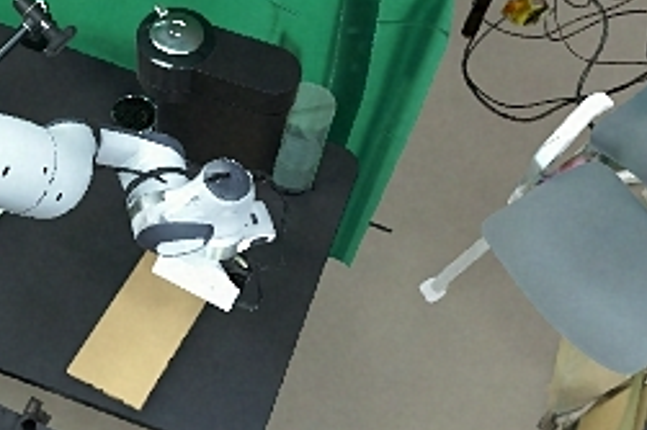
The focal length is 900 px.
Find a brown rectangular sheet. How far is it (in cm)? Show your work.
Pixel: (122, 356)
Edge pixels: (105, 309), (174, 352)
Size in pixels = sqrt((174 - 105)^2 + (352 - 309)^2) = 81 px
Physical size: about 14.9 cm
Distance = focal length * physical size / size in pixels = 900 * 14.9 / 81 = 165.6 cm
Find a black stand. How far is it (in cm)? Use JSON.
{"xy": [39, 21], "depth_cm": 162.2}
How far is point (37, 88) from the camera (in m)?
1.82
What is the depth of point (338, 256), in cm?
242.2
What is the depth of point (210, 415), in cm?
156.2
